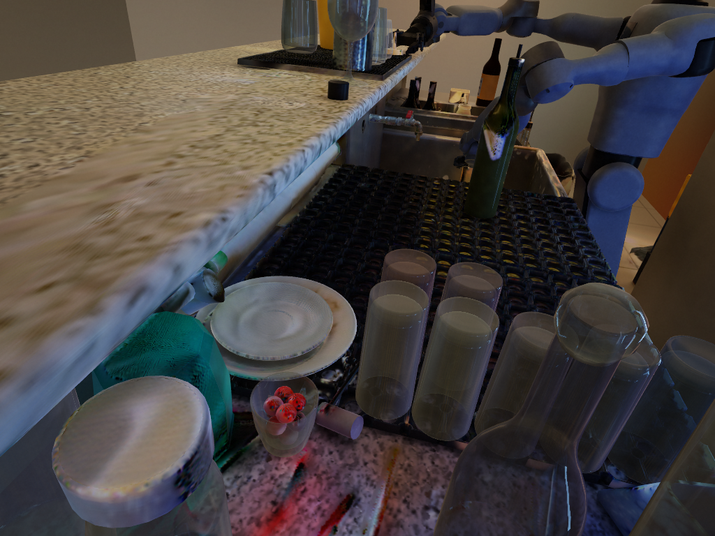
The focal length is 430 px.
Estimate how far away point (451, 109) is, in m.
1.90
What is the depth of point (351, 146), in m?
1.22
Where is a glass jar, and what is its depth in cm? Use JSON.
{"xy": [160, 462], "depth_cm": 21.2}
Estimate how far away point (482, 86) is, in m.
1.90
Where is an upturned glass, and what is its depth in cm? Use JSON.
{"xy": [401, 303], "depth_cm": 40.2}
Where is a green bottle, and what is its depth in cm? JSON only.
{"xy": [498, 118], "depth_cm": 81.5}
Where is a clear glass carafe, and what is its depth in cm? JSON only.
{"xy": [525, 449], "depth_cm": 26.7}
